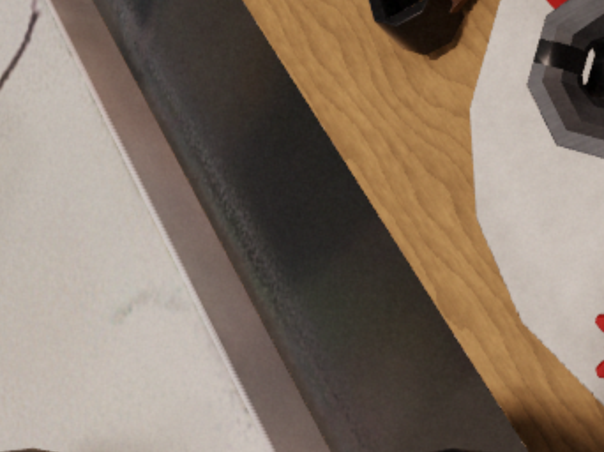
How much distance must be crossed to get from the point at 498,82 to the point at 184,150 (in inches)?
44.54

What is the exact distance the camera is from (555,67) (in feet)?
0.607

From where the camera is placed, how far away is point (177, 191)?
28.1 centimetres

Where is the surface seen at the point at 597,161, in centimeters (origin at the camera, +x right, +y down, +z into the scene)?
(6.2, -1.4, 24.4)

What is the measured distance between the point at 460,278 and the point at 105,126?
4.17 inches

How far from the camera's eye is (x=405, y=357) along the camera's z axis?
3.756 feet

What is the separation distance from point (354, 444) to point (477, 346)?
34.90 inches

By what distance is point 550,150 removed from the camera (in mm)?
251

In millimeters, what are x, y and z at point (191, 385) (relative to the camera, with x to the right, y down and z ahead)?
(-24, 35, 256)

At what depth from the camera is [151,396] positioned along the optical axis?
26.4 cm

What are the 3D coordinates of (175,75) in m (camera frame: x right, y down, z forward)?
(-0.155, -0.186, 1.395)

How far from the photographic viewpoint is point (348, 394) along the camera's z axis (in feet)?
3.897

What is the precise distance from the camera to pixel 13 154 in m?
0.308

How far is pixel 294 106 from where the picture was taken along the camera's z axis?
1.263 meters

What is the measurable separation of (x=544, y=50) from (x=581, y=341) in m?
0.081

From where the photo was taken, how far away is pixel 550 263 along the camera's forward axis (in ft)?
0.819

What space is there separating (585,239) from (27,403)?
0.146 metres
